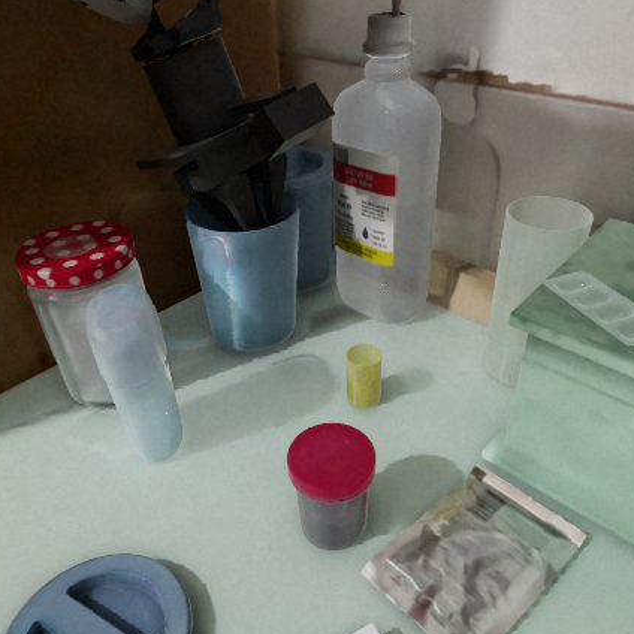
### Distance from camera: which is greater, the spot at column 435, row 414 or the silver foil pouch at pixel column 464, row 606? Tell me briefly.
I think the spot at column 435, row 414.

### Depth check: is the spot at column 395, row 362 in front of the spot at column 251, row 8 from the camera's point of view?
Yes

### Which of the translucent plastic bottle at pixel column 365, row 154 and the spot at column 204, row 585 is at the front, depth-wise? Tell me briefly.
The closer one is the spot at column 204, row 585.

